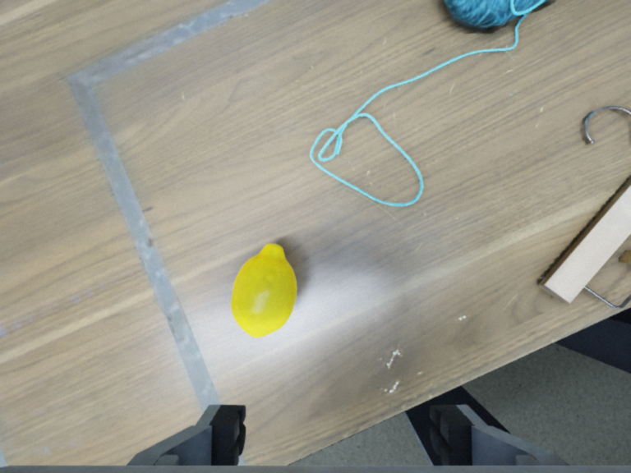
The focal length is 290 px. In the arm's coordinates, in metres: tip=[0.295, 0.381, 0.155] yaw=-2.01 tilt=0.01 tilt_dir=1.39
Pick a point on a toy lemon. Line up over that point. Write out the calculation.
Toy lemon: pixel (273, 275)
Spot straight below the gripper: (326, 318)
Error right in the image ≈ -0.047 m
Error up in the image ≈ 0.050 m
Image right, in the arm's axes = (cos(yaw), sin(yaw)) = (cos(-2.01), sin(-2.01)) = (-0.425, -0.905)
Image up, in the arm's axes = (-sin(yaw), cos(yaw)) = (0.905, -0.425)
Move = error right · image right + error up · image up = -0.047 · (-0.425, -0.905) + 0.050 · (0.905, -0.425) = (0.065, 0.021) m
Target = tip + move = (0.295, 0.381) + (0.065, 0.021) = (0.360, 0.402) m
Length of the move = √(0.065² + 0.021²) = 0.068 m
Already lined up (within 0.02 m)? 0.068 ≥ 0.02, so no
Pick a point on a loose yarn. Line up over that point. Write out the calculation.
Loose yarn: pixel (516, 35)
Spot straight below the gripper: (326, 318)
Error right in the image ≈ 0.203 m
Error up in the image ≈ 0.299 m
Image right, in the arm's axes = (cos(yaw), sin(yaw)) = (cos(-2.01), sin(-2.01)) = (-0.425, -0.905)
Image up, in the arm's axes = (-sin(yaw), cos(yaw)) = (0.905, -0.425)
Move = error right · image right + error up · image up = 0.203 · (-0.425, -0.905) + 0.299 · (0.905, -0.425) = (0.184, -0.311) m
Target = tip + move = (0.295, 0.381) + (0.184, -0.311) = (0.479, 0.070) m
Length of the move = √(0.184² + (-0.311)²) = 0.361 m
Already lined up (within 0.02 m)? 0.361 ≥ 0.02, so no
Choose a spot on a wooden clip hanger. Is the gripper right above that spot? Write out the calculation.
Wooden clip hanger: pixel (586, 249)
Spot straight below the gripper: (326, 318)
Error right in the image ≈ 0.258 m
Error up in the image ≈ 0.072 m
Image right, in the arm's axes = (cos(yaw), sin(yaw)) = (cos(-2.01), sin(-2.01)) = (-0.425, -0.905)
Image up, in the arm's axes = (-sin(yaw), cos(yaw)) = (0.905, -0.425)
Move = error right · image right + error up · image up = 0.258 · (-0.425, -0.905) + 0.072 · (0.905, -0.425) = (-0.044, -0.264) m
Target = tip + move = (0.295, 0.381) + (-0.044, -0.264) = (0.251, 0.117) m
Length of the move = √((-0.044)² + (-0.264)²) = 0.268 m
Lined up (within 0.02 m)? 0.268 ≥ 0.02, so no
